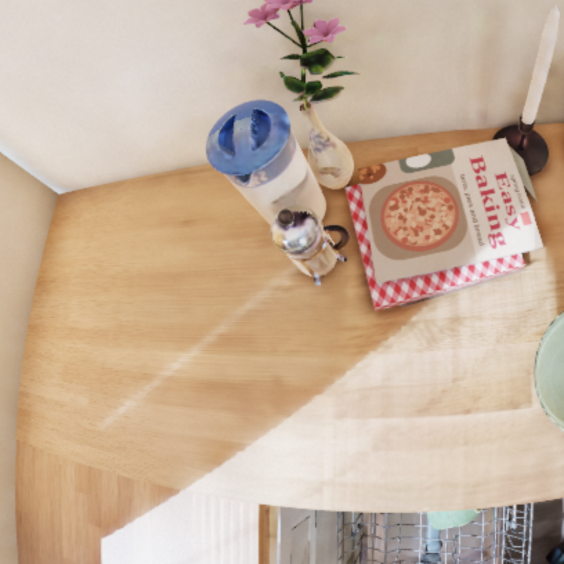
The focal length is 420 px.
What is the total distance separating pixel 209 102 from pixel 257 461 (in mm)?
615

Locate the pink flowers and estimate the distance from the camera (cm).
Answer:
(324,28), 42.1 cm

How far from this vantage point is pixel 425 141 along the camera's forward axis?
2.356ft

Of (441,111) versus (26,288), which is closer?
(441,111)

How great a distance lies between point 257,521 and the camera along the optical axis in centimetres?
62.5

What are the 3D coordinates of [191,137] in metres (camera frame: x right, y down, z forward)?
(-0.185, -0.282, 0.786)

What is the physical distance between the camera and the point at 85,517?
28.79 inches

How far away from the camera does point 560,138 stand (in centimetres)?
62.3

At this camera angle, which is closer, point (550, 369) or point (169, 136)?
point (550, 369)

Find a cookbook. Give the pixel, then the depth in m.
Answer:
[443, 208], 0.643 m

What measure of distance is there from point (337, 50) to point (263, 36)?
0.114 m

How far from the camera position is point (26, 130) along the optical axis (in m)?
0.762

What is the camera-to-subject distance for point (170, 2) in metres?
0.472

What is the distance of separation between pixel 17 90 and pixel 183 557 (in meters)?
0.914

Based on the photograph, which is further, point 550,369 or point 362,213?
point 362,213

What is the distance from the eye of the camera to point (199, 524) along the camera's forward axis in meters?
0.654

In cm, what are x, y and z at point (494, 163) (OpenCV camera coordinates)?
(36.3, -19.7, 63.1)

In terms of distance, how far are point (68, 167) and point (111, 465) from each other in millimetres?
680

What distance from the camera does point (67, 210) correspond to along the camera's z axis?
1005mm

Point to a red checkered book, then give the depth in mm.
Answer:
(452, 278), 612 mm
